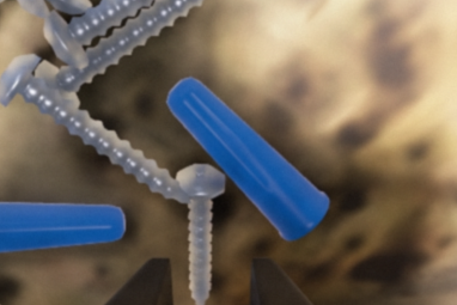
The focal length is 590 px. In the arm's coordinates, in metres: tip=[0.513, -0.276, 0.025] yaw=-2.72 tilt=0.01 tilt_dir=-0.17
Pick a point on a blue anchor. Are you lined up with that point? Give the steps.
Blue anchor: at (207, 122)
Spot straight below the gripper: (213, 235)
Offset right in the image ≈ -0.001 m
Offset up in the image ≈ 0.023 m
Image right, in the arm's axes = (cos(yaw), sin(yaw)) = (cos(-2.72), sin(-2.72)) = (-0.912, -0.409)
Image up, in the arm's axes = (-sin(yaw), cos(yaw)) = (0.409, -0.912)
Move = offset right · image right + offset up · image up = -0.001 · (-0.912, -0.409) + 0.023 · (0.409, -0.912) = (0.010, -0.021) m
Goal = tip + move = (0.513, -0.276) + (0.010, -0.021) = (0.523, -0.297) m
Length of the move = √(0.010² + (-0.021)²) = 0.023 m
Lined up (within 0.02 m)? 0.023 ≥ 0.02, so no
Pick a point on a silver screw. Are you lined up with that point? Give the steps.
Silver screw: at (200, 227)
Spot straight below the gripper: (213, 235)
Offset right in the image ≈ -0.002 m
Offset up in the image ≈ 0.005 m
Image right, in the arm's axes = (cos(yaw), sin(yaw)) = (cos(-2.72), sin(-2.72)) = (-0.912, -0.409)
Image up, in the arm's axes = (-sin(yaw), cos(yaw)) = (0.409, -0.912)
Move = offset right · image right + offset up · image up = -0.002 · (-0.912, -0.409) + 0.005 · (0.409, -0.912) = (0.004, -0.004) m
Goal = tip + move = (0.513, -0.276) + (0.004, -0.004) = (0.517, -0.280) m
Length of the move = √(0.004² + (-0.004)²) = 0.006 m
Lined up (within 0.02 m)? 0.006 < 0.02, so yes
